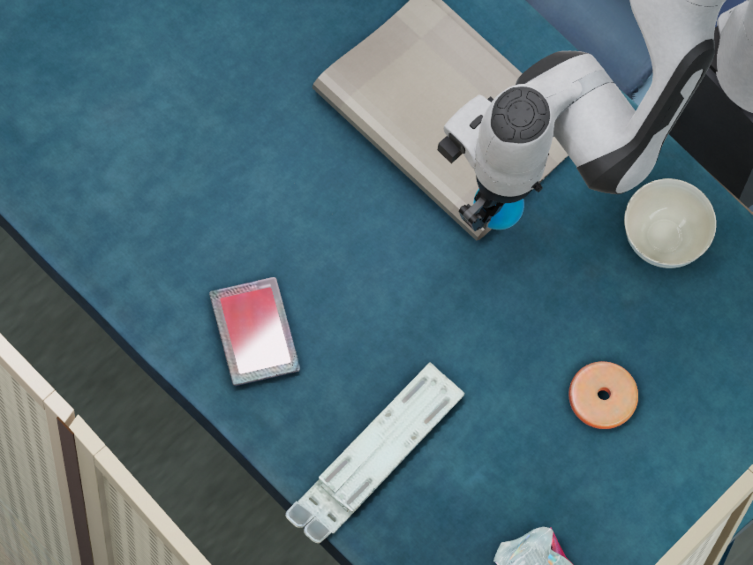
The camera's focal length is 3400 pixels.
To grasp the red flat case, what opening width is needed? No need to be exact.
approximately 0.1 metres

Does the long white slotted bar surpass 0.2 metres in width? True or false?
false

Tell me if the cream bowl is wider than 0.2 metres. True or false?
false

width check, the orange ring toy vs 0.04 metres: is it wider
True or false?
true

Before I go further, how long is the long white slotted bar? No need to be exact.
approximately 0.3 metres

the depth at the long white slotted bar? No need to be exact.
approximately 4.3 metres

